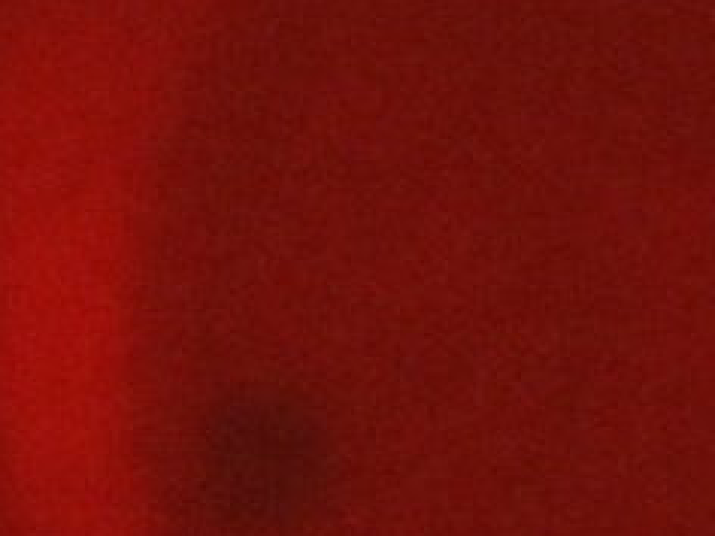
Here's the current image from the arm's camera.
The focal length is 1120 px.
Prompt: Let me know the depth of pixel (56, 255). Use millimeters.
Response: 112

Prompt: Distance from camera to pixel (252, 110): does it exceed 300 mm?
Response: no

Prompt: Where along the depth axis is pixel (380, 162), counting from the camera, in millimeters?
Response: 112

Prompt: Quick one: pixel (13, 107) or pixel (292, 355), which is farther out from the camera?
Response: pixel (292, 355)

